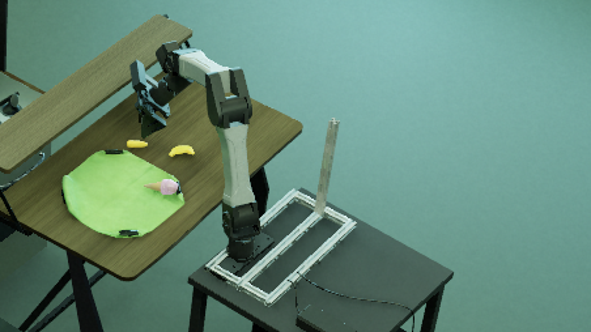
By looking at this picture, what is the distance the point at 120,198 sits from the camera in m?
4.462

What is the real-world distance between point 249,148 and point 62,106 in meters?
0.504

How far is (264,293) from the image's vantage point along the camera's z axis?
428.6cm

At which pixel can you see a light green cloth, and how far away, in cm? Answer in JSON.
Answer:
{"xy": [127, 213], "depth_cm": 441.9}

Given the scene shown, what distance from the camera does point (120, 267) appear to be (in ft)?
14.003

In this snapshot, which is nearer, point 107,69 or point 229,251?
point 229,251

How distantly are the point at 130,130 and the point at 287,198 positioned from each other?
1.505 ft

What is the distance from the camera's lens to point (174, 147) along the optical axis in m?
4.648

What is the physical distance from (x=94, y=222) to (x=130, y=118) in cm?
43.5

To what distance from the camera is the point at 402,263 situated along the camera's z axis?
14.625 ft

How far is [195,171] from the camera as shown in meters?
4.579

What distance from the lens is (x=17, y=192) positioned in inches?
174.57

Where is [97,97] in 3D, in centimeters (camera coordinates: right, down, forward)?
(-50.3, -17.4, 456.6)

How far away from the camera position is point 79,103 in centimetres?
453.6

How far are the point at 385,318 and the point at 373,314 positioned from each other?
0.030 meters

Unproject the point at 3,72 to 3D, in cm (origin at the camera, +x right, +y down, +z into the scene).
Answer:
(-82.4, -26.4, 506.8)
